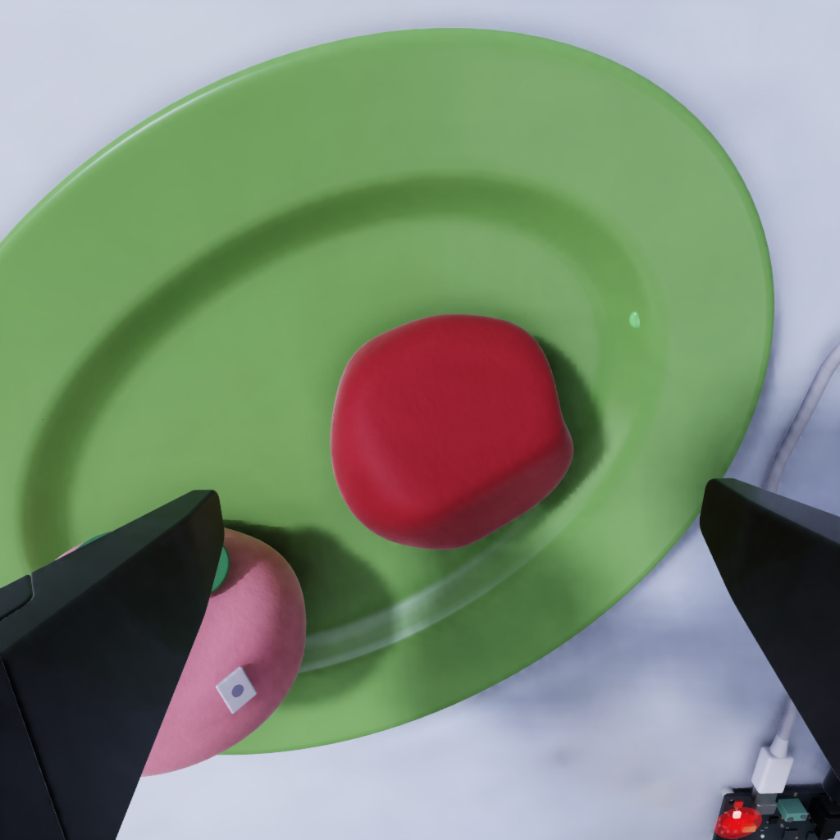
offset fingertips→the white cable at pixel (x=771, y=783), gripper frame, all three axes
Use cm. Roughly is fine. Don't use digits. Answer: twelve centimetres right, fifteen centimetres down, six centimetres forward
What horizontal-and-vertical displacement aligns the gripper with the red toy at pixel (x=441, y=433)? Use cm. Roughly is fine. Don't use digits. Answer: zero centimetres left, one centimetre up
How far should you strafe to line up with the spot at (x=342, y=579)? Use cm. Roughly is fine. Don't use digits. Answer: three centimetres left
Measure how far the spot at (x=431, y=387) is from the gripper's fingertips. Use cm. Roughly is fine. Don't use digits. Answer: three centimetres
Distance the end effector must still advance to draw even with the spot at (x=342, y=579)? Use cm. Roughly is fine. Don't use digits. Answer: five centimetres
